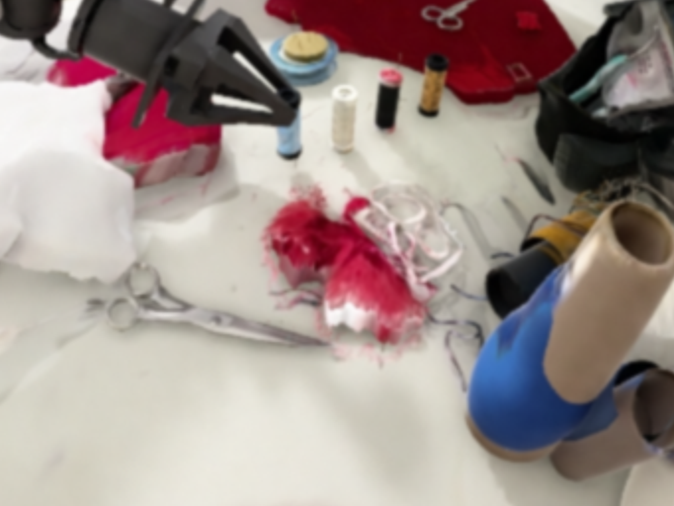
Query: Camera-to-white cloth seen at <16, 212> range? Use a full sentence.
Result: The estimated depth of the white cloth seen at <16, 212> from the camera is 13.1 inches.
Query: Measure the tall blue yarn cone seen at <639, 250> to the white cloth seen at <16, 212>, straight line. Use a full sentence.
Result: The Euclidean distance from the tall blue yarn cone seen at <639, 250> to the white cloth seen at <16, 212> measures 14.5 inches.
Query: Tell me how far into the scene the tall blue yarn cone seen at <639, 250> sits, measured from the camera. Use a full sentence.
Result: The range from the camera to the tall blue yarn cone seen at <639, 250> is 8.8 inches.
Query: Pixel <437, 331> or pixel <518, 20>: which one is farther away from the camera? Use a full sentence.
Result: Of pixel <437, 331> and pixel <518, 20>, the one sitting further away is pixel <518, 20>.
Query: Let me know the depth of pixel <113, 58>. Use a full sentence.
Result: In camera coordinates, pixel <113, 58> has a depth of 13.1 inches.
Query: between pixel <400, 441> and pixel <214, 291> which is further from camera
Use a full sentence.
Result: Of pixel <400, 441> and pixel <214, 291>, the one with the larger depth is pixel <214, 291>.
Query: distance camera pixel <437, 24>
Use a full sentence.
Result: The depth of pixel <437, 24> is 21.5 inches.
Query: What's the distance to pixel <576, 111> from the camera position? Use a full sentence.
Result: From the viewpoint of this photo, pixel <576, 111> is 14.7 inches away.
